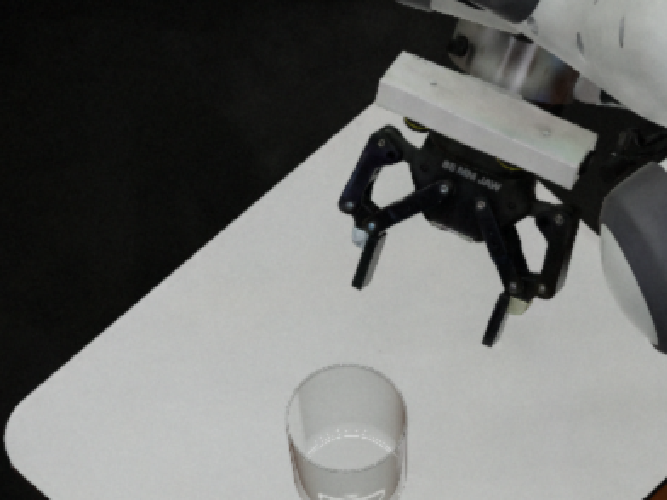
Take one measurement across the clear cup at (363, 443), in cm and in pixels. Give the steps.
Physical size ≈ 7.9 cm
Edges: (287, 443), (406, 443)
Apparent size = 406 - 287 = 119 px
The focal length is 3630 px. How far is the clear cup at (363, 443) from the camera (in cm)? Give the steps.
Distance from the camera = focal length · physical size / apparent size = 3630 · 7.9 / 119 = 241.0 cm
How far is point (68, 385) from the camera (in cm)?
251.9
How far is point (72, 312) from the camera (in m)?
3.258
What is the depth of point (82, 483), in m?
2.486
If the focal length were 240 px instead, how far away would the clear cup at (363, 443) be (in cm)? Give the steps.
Distance from the camera = focal length · physical size / apparent size = 240 · 7.9 / 119 = 15.9 cm
